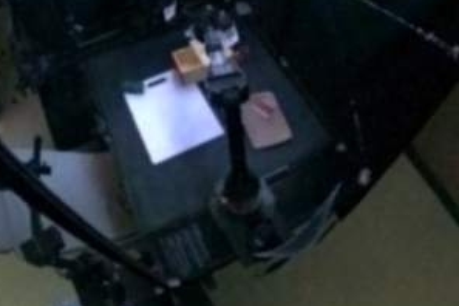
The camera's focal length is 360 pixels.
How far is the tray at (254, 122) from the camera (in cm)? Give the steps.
True size ≈ 14.5 cm
Opposite edges: (245, 127), (281, 112)
Size in pixels = sqrt((281 - 245)^2 + (127 - 112)^2) = 39 px
Distance = focal length * true size / size in pixels = 360 * 14.5 / 39 = 133.8 cm
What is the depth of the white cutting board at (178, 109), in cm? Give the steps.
True size ≈ 28.0 cm
Opposite edges: (137, 128), (205, 98)
Size in pixels = sqrt((205 - 137)^2 + (128 - 98)^2) = 74 px
Distance = focal length * true size / size in pixels = 360 * 28.0 / 74 = 136.2 cm
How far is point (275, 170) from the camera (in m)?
1.220
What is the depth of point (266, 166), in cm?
122.9
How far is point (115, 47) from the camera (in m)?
1.494
